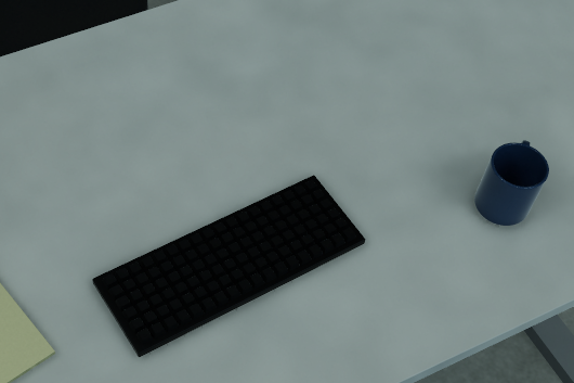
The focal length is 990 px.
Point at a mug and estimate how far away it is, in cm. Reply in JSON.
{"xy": [526, 174], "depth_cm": 141.7}
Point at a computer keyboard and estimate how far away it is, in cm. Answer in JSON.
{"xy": [304, 212], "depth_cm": 139.3}
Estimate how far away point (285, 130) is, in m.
1.50
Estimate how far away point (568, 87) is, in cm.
157.7
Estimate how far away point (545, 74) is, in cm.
159.0
